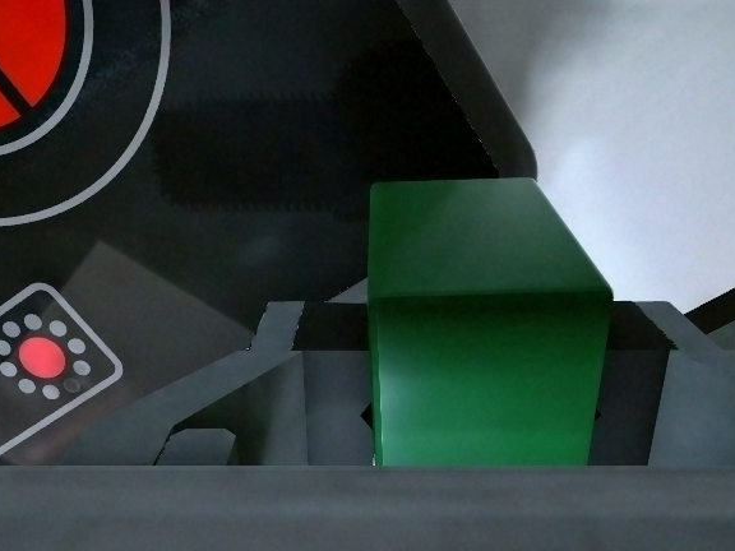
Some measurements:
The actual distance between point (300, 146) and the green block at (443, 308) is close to 7.4 cm.
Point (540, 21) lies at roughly 12.1 cm from the camera.
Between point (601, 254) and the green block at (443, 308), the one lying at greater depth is point (601, 254).
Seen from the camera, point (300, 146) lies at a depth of 12.8 cm.
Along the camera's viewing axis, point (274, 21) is 11.9 cm out.
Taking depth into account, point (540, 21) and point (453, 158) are 3.1 cm apart.
